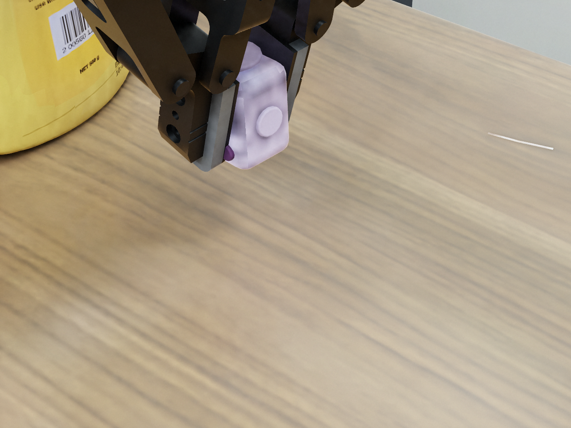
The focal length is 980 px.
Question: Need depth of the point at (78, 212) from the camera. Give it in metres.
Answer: About 0.355m.

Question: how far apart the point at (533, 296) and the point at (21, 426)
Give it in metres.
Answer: About 0.165m.

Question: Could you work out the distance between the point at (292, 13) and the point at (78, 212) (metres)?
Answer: About 0.115m.

